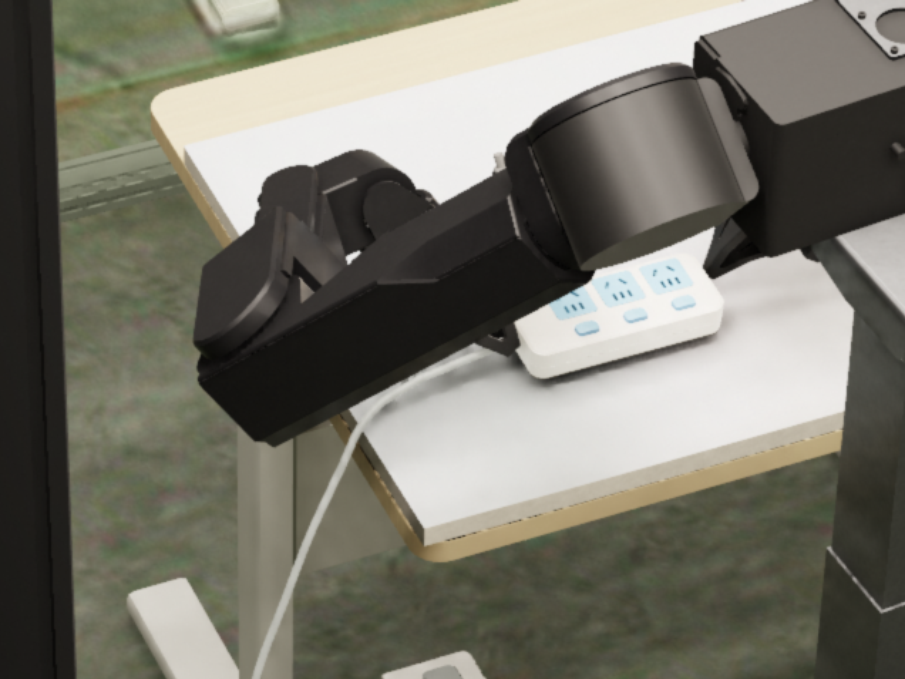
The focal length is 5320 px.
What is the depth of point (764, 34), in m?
3.61
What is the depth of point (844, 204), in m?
3.62
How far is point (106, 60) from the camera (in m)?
5.63
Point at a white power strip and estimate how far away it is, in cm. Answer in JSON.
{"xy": [608, 305], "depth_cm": 418.0}
